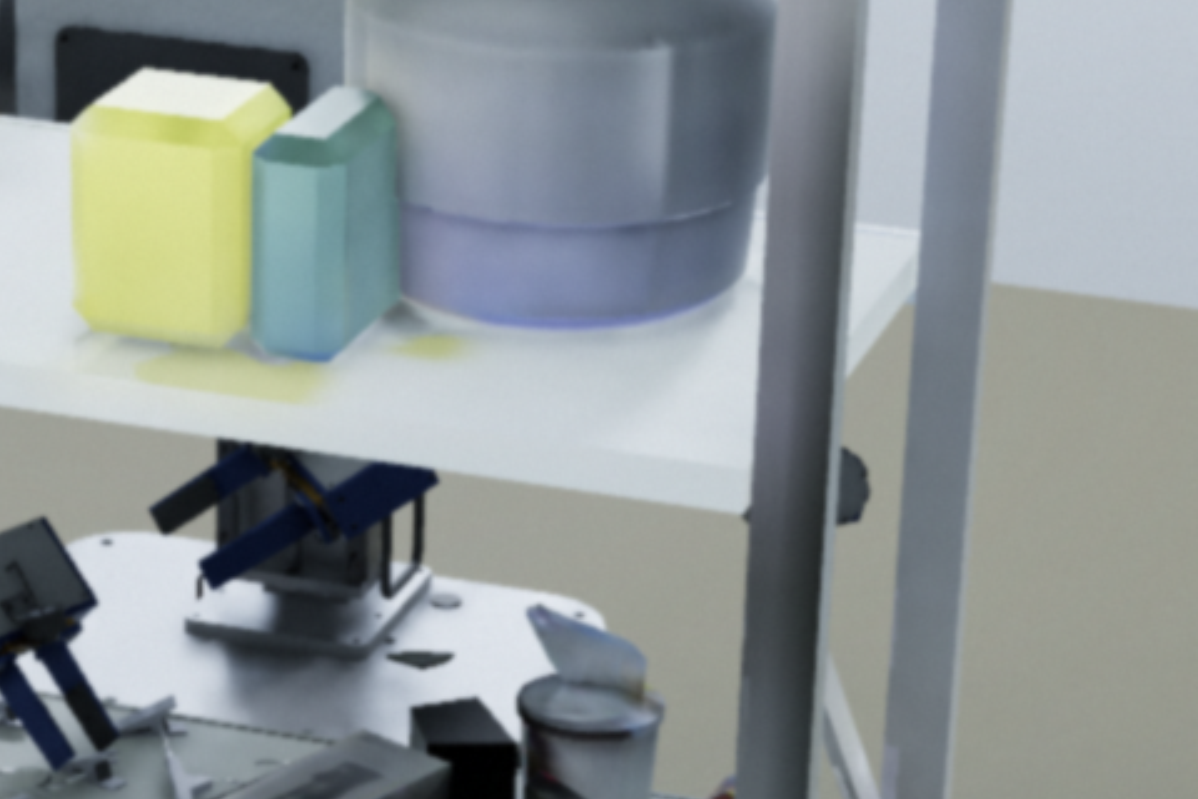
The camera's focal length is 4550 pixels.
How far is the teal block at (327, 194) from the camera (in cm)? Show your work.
Actual size ≈ 18.5 cm
Edge pixels: (324, 361), (329, 90)
Apparent size = sqrt((329 - 324)^2 + (361 - 90)^2) = 271 px
Distance from the camera = focal length * actual size / apparent size = 4550 * 18.5 / 271 = 310.6 cm
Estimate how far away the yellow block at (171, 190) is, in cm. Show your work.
Actual size ≈ 18.0 cm
Edge pixels: (151, 339), (187, 73)
Apparent size = sqrt((187 - 151)^2 + (339 - 73)^2) = 268 px
Distance from the camera = focal length * actual size / apparent size = 4550 * 18.0 / 268 = 305.6 cm
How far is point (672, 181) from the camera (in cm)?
299.4
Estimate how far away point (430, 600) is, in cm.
404.5
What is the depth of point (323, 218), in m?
2.934
